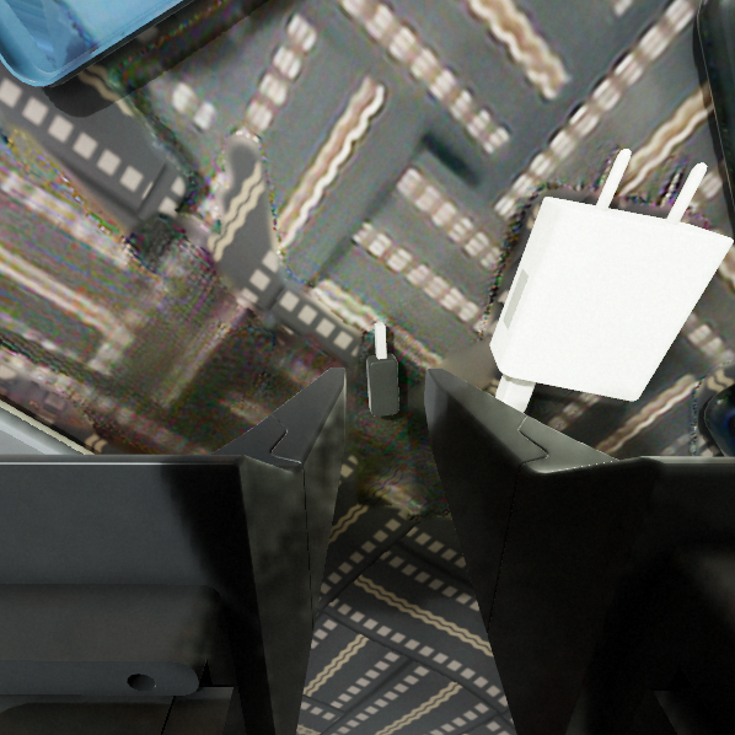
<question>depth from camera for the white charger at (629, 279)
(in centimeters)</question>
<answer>Roughly 11.9 cm</answer>
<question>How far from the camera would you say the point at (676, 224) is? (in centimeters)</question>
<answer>Roughly 12.1 cm</answer>
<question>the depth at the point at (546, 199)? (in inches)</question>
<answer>Roughly 5.0 in</answer>
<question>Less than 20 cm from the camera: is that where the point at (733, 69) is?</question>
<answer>Yes</answer>
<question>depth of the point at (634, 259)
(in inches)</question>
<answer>Roughly 4.6 in</answer>
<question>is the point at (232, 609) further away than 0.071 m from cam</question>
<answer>No</answer>
